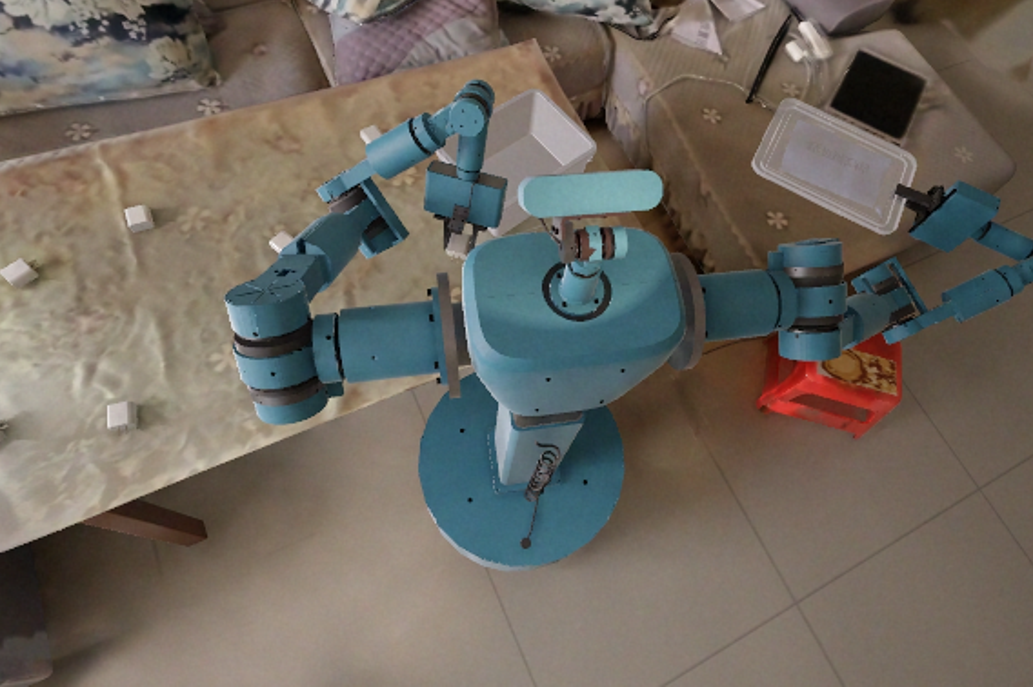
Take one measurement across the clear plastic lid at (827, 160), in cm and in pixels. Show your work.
Physical size ≈ 30.6 cm
Edges: (767, 130), (905, 199)
Size in pixels = √((905 - 767)² + (199 - 130)²) = 154 px
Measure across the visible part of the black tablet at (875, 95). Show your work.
Physical size ≈ 28.1 cm
Edges: (842, 79), (914, 113)
Size in pixels = √((914 - 842)² + (113 - 79)²) = 80 px
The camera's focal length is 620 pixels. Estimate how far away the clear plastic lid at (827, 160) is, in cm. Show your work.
Distance from the camera = focal length · physical size / size in pixels = 620 · 30.6 / 154 = 123.2 cm
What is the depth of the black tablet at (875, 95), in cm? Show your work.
Distance from the camera = focal length · physical size / size in pixels = 620 · 28.1 / 80 = 217.8 cm
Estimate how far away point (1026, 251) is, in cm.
120.5
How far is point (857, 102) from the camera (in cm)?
220.7
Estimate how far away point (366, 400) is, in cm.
122.6
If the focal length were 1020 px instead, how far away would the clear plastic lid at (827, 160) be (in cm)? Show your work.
Distance from the camera = focal length · physical size / size in pixels = 1020 · 30.6 / 154 = 202.7 cm
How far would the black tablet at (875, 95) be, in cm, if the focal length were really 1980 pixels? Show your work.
Distance from the camera = focal length · physical size / size in pixels = 1980 · 28.1 / 80 = 695.5 cm
